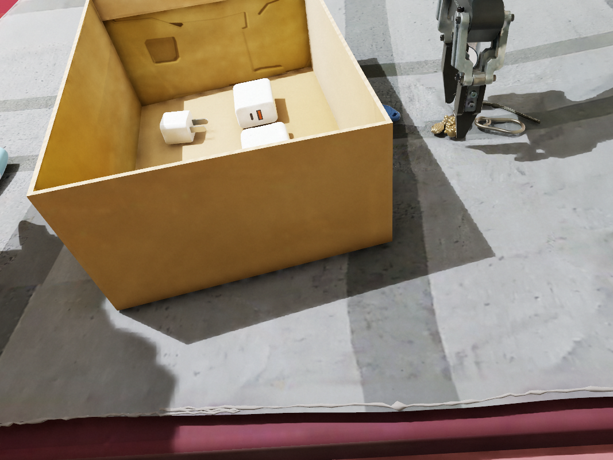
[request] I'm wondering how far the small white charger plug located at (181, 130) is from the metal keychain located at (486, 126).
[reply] 29.3 cm.
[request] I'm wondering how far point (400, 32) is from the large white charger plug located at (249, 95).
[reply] 23.2 cm.
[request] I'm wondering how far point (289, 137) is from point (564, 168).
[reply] 25.2 cm.
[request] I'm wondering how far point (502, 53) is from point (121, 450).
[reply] 38.6 cm.
